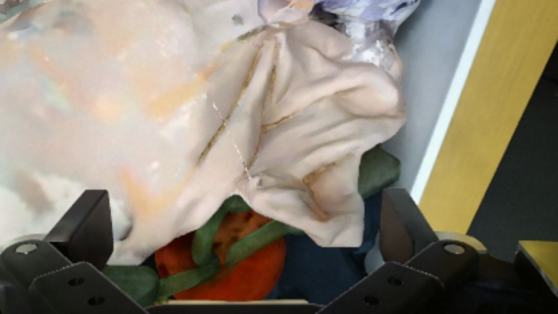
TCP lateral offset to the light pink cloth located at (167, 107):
36 mm left
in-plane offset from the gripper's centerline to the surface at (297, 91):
23 mm right; 19 mm up
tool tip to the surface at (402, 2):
176 mm
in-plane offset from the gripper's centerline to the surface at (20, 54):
97 mm left; 44 mm up
